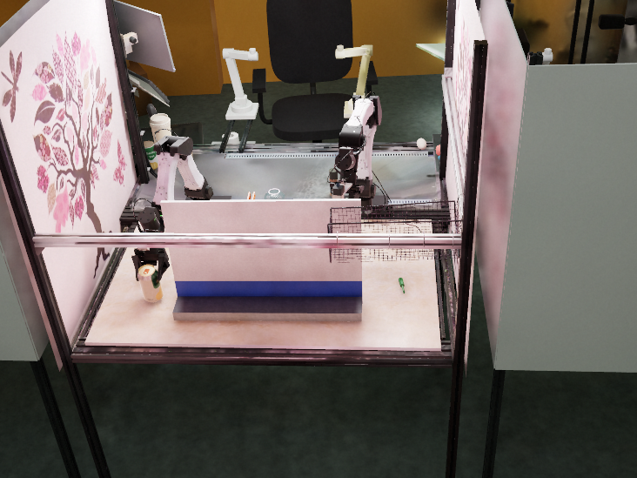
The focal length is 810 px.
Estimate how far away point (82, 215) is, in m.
2.708
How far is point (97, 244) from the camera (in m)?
2.243
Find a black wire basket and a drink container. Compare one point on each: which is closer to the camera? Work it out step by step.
Black wire basket: pixel (455, 218), depth ≈ 230.6 cm
Drink container: pixel (155, 291), depth ≈ 264.0 cm
Compare the depths: 230.6 < 264.0
Answer: black wire basket
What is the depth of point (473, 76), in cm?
187.4
